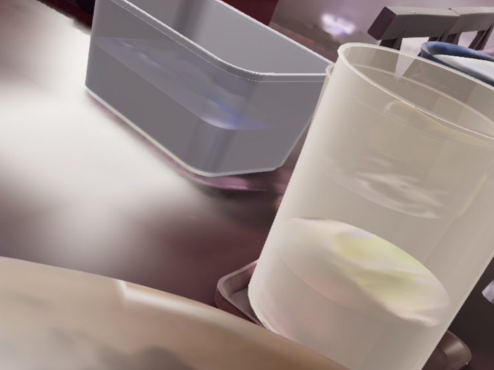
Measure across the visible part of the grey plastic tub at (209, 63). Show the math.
Real span ≈ 15.3 cm
Opposite edges: (92, 21), (300, 135)
Apparent span = √((300 − 92)² + (135 − 21)²) = 237 px
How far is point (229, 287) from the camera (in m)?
0.383
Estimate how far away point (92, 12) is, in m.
0.673
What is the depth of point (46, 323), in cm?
26.4
